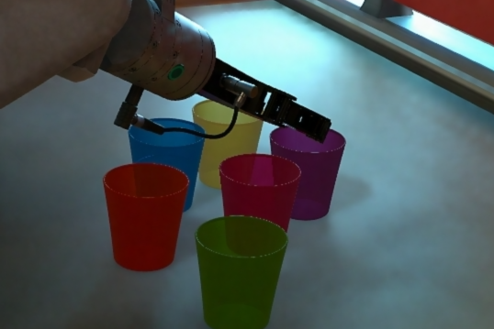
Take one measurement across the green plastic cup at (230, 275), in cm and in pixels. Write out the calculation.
Real span ~ 6.5 cm
Edges: (200, 275), (278, 275)
Apparent span = 278 - 200 = 78 px
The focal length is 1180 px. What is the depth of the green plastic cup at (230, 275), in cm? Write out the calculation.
Depth = focal length * real span / apparent span = 1180 * 6.5 / 78 = 98.3 cm
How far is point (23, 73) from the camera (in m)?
0.66
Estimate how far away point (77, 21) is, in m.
0.67
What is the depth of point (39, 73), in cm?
66.9
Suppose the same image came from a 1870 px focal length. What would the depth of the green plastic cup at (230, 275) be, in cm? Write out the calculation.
Depth = focal length * real span / apparent span = 1870 * 6.5 / 78 = 155.8 cm
